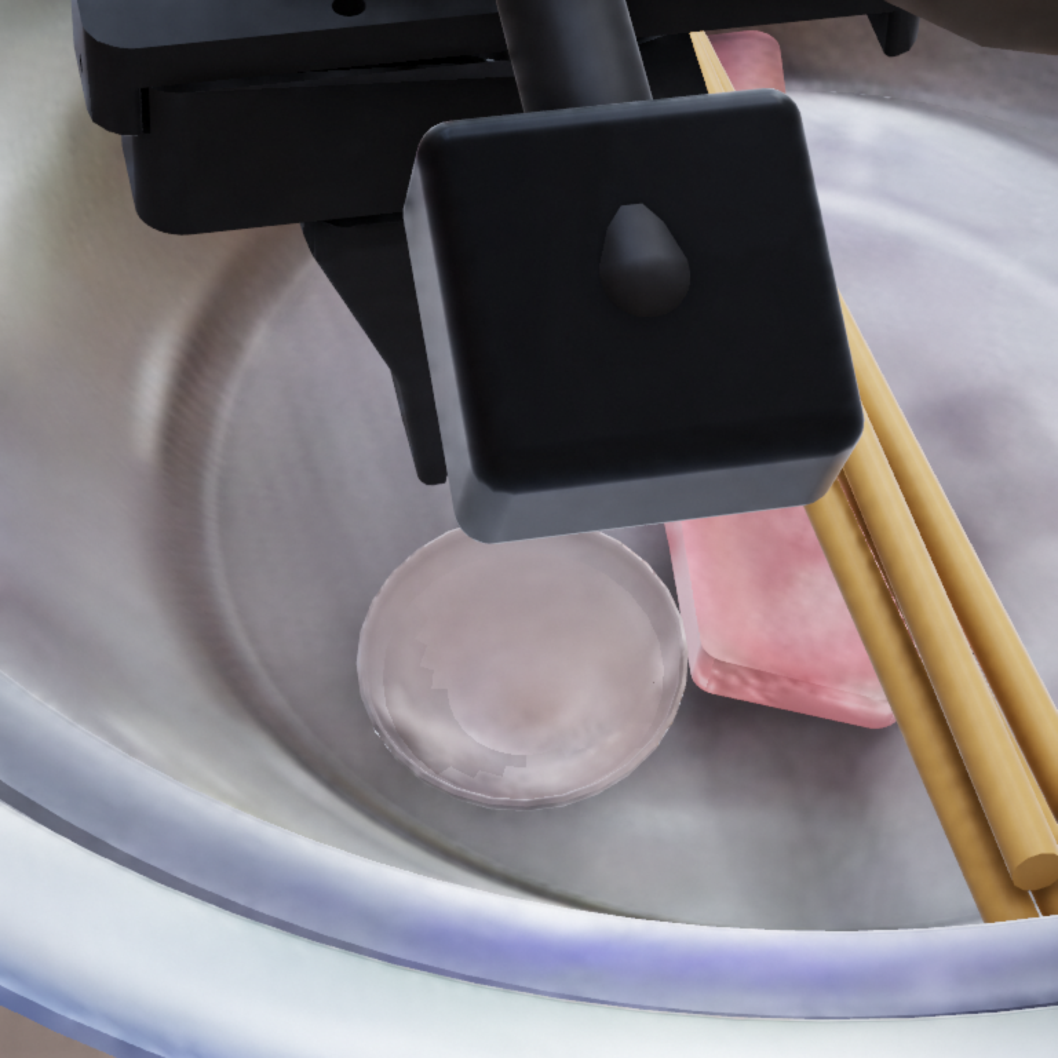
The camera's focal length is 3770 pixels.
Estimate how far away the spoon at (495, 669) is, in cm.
50.4
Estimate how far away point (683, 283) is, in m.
0.392
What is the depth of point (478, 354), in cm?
38.8
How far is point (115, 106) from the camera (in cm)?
44.0
